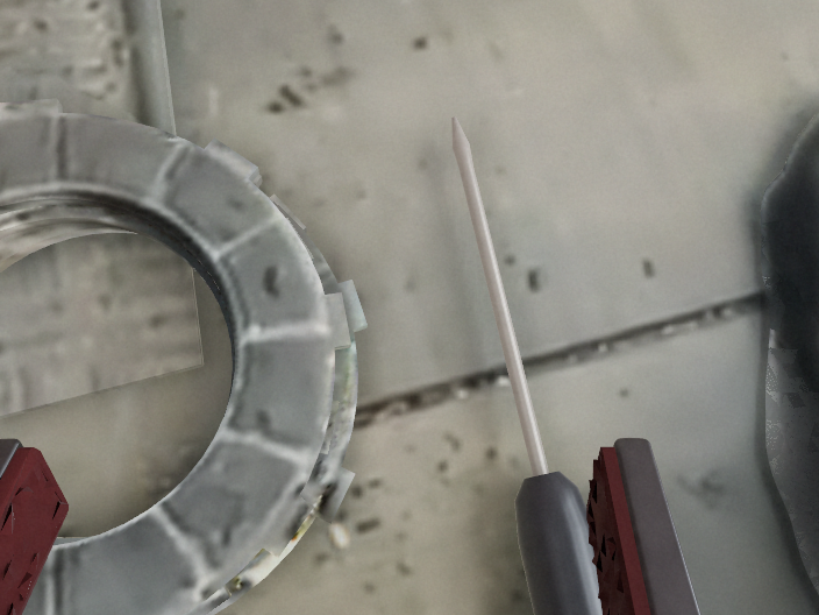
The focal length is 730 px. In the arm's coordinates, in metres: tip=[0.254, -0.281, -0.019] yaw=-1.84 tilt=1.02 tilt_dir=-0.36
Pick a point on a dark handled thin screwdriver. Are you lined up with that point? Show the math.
Dark handled thin screwdriver: at (546, 497)
Spot straight below the gripper: (326, 486)
Error right in the picture ~ 0.044 m
Error up in the picture ~ -0.002 m
Picture right, in the arm's axes = (cos(yaw), sin(yaw)) = (cos(-1.84), sin(-1.84)) = (-0.266, -0.964)
Picture up, in the arm's axes = (-sin(yaw), cos(yaw)) = (0.964, -0.266)
Move = error right * picture right + error up * picture up = 0.044 * (-0.266, -0.964) + (-0.002) * (0.964, -0.266) = (-0.014, -0.042) m
Target = tip + move = (0.254, -0.281) + (-0.014, -0.042) = (0.240, -0.323) m
Distance to move = sqrt((-0.014)**2 + (-0.042)**2) = 0.044 m
Lined up (within 0.02 m)? 0.044 >= 0.02, so no
